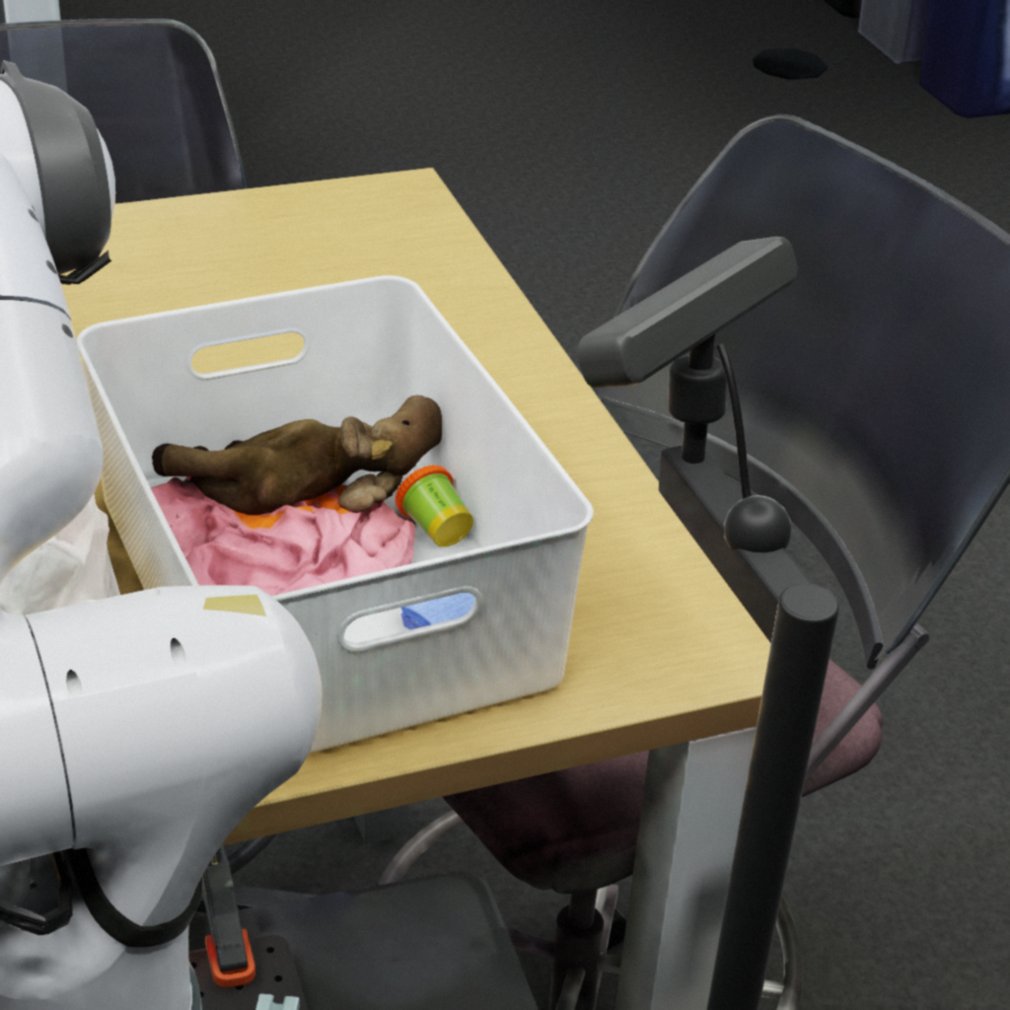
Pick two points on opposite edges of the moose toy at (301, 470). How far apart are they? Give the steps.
Actual size ≈ 20.0 cm
Edge pixels: (199, 490), (437, 444)
Size in the image = sqrt((437 - 199)^2 + (490 - 444)^2) = 242 px
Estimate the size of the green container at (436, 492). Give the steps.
Actual size ≈ 6.8 cm
Edge pixels: (408, 476), (466, 534)
Size in the image = sqrt((466 - 408)^2 + (534 - 476)^2) = 82 px
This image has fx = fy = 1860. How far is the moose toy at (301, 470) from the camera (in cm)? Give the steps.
Depth = focal length * actual size / size in the image = 1860 * 20.0 / 242 = 153.7 cm
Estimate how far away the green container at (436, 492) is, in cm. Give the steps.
Depth = focal length * actual size / size in the image = 1860 * 6.8 / 82 = 154.2 cm
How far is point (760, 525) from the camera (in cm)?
101.8
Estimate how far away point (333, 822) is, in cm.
264.5
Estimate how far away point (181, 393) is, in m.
1.549
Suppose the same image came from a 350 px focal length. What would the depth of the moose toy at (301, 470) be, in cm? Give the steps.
Depth = focal length * actual size / size in the image = 350 * 20.0 / 242 = 28.9 cm
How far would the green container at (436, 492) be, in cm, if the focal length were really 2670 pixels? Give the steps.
Depth = focal length * actual size / size in the image = 2670 * 6.8 / 82 = 221.4 cm
